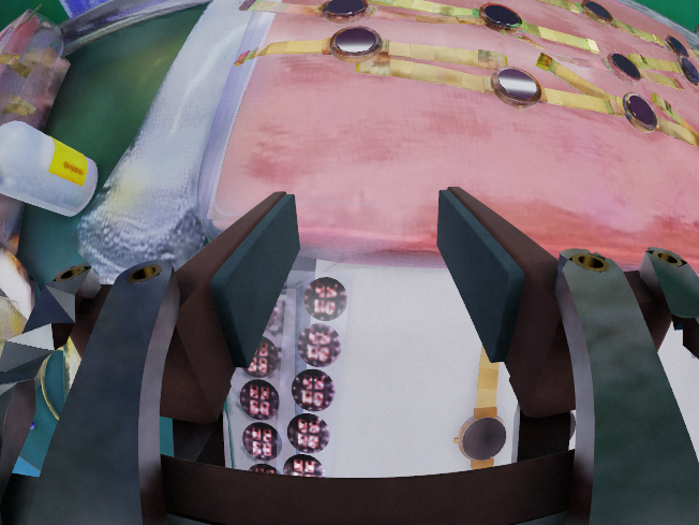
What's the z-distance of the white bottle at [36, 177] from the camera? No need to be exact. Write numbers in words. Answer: twenty-one centimetres
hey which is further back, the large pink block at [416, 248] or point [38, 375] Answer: point [38, 375]
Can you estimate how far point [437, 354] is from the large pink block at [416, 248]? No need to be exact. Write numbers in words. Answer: nine centimetres
